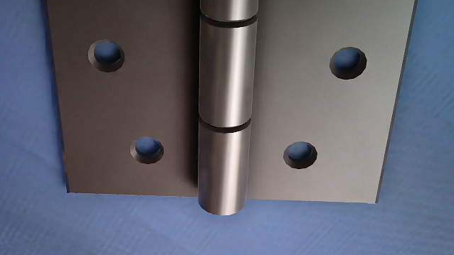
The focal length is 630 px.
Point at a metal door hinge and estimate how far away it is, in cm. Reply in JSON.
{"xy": [237, 23], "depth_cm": 12.3}
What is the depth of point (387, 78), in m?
0.137
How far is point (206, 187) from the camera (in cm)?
14.4
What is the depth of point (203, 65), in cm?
12.9
